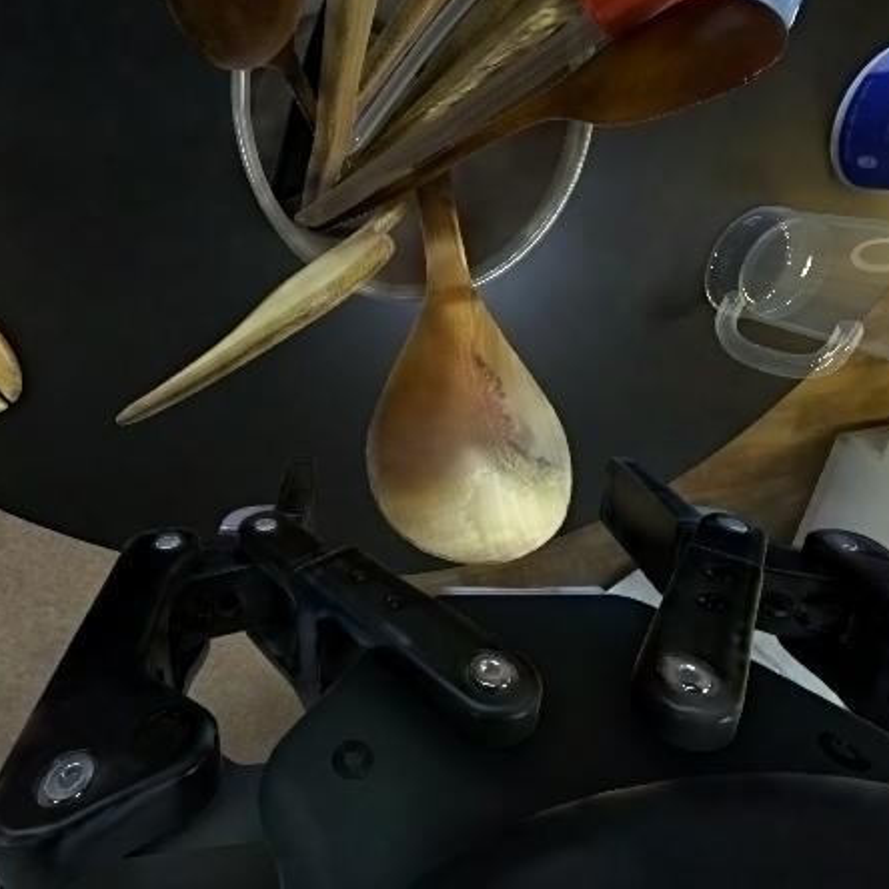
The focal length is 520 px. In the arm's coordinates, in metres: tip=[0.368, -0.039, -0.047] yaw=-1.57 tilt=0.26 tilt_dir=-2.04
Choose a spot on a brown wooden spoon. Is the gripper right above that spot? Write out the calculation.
Brown wooden spoon: pixel (749, 37)
Where the gripper would land: (441, 453)
Gap right in the image ~ 0.097 m
Gap up in the image ~ 0.124 m
Image right, in the arm's axes = (cos(yaw), sin(yaw)) = (cos(-1.57), sin(-1.57)) = (0.001, -1.000)
Image up, in the arm's axes = (-sin(yaw), cos(yaw)) = (1.000, 0.001)
Move = gap right * image right + gap up * image up = 0.097 * (0.001, -1.000) + 0.124 * (1.000, 0.001) = (0.124, -0.097) m
New position = tip + move = (0.368, -0.039) + (0.124, -0.097) = (0.492, -0.136) m
Distance to move = sqrt(0.124**2 + (-0.097)**2) = 0.157 m
Lined up (within 0.02 m)? 0.157 >= 0.02, so no
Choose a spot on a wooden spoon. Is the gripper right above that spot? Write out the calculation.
Wooden spoon: pixel (485, 447)
Where the gripper would land: (441, 453)
Gap right in the image ~ 0.015 m
Gap up in the image ~ 0.002 m
Image right, in the arm's axes = (cos(yaw), sin(yaw)) = (cos(-1.57), sin(-1.57)) = (0.001, -1.000)
Image up, in the arm's axes = (-sin(yaw), cos(yaw)) = (1.000, 0.001)
Move = gap right * image right + gap up * image up = 0.015 * (0.001, -1.000) + 0.002 * (1.000, 0.001) = (0.002, -0.015) m
New position = tip + move = (0.368, -0.039) + (0.002, -0.015) = (0.370, -0.054) m
Distance to move = sqrt(0.002**2 + (-0.015)**2) = 0.015 m
Lined up (within 0.02 m)? 0.015 < 0.02, so yes
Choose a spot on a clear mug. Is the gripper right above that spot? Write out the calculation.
Clear mug: pixel (837, 273)
Where the gripper would land: (441, 453)
Gap right in the image ~ 0.339 m
Gap up in the image ~ 0.023 m
Image right, in the arm's axes = (cos(yaw), sin(yaw)) = (cos(-1.57), sin(-1.57)) = (0.001, -1.000)
Image up, in the arm's axes = (-sin(yaw), cos(yaw)) = (1.000, 0.001)
Move = gap right * image right + gap up * image up = 0.339 * (0.001, -1.000) + 0.023 * (1.000, 0.001) = (0.023, -0.339) m
New position = tip + move = (0.368, -0.039) + (0.023, -0.339) = (0.391, -0.378) m
Distance to move = sqrt(0.023**2 + (-0.339)**2) = 0.340 m
Lined up (within 0.02 m)? 0.340 >= 0.02, so no
